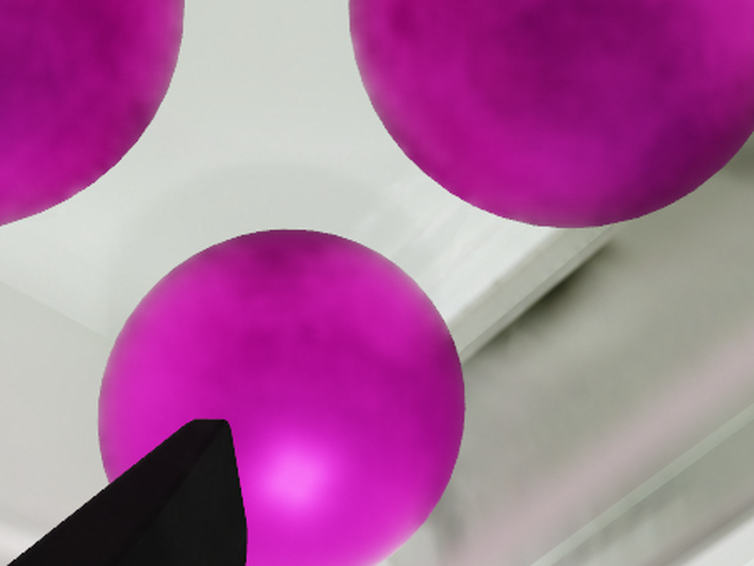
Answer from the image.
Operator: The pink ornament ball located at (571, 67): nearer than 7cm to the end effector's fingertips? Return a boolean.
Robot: True
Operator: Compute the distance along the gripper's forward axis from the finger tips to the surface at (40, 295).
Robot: About 8.6cm.
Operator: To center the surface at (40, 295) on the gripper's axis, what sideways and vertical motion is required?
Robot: 9.0cm to the left, 4.5cm down.
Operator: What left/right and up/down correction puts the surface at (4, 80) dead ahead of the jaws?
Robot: 6.3cm to the left, 1.8cm up.
